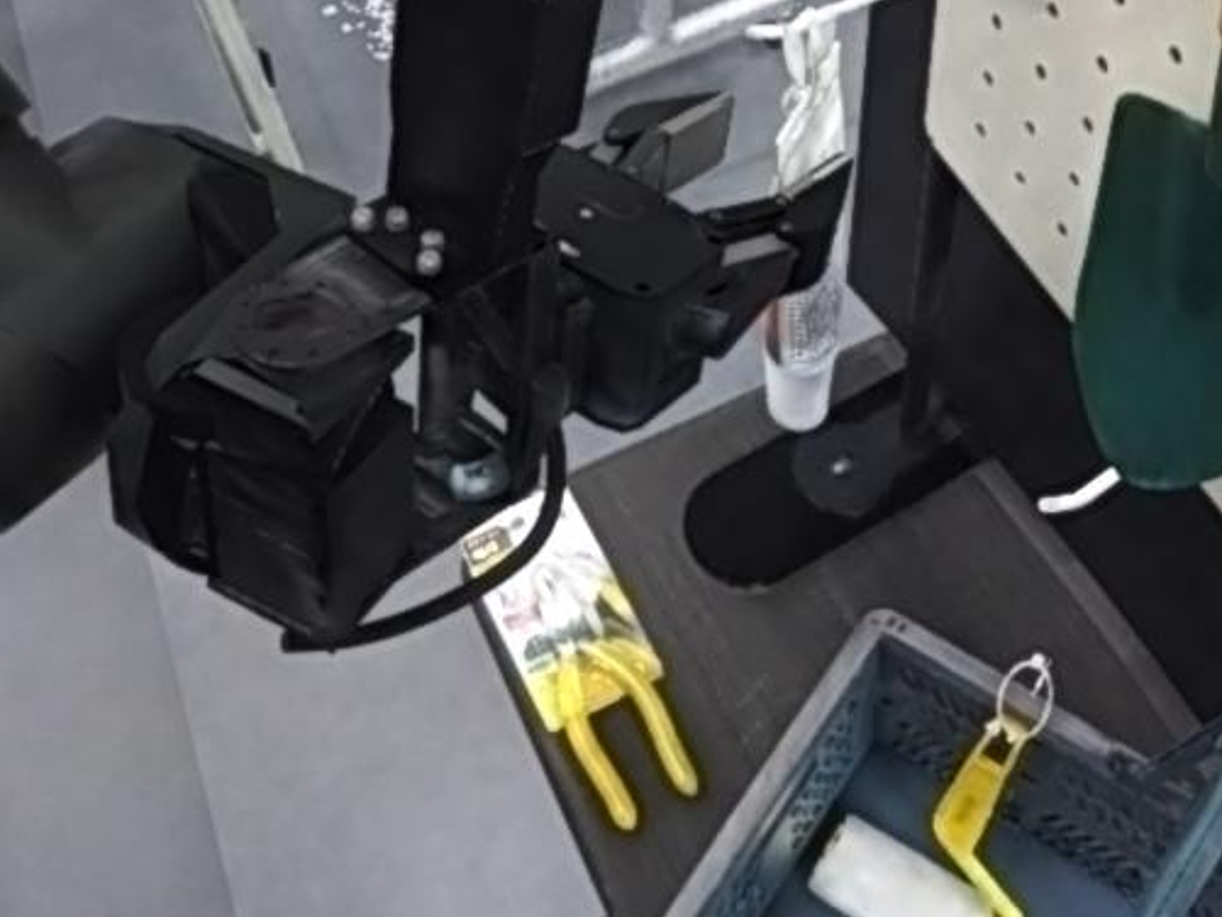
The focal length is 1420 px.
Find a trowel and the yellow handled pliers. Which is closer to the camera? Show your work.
Trowel: at (1167, 403), depth ≈ 32.7 cm
Yellow handled pliers: at (569, 657), depth ≈ 77.7 cm
Depths: 32.7 < 77.7
Answer: trowel
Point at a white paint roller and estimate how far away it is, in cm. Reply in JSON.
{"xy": [871, 871], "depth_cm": 67.5}
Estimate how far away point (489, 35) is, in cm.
32.6
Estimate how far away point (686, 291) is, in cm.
41.2
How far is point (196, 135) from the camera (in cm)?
41.5
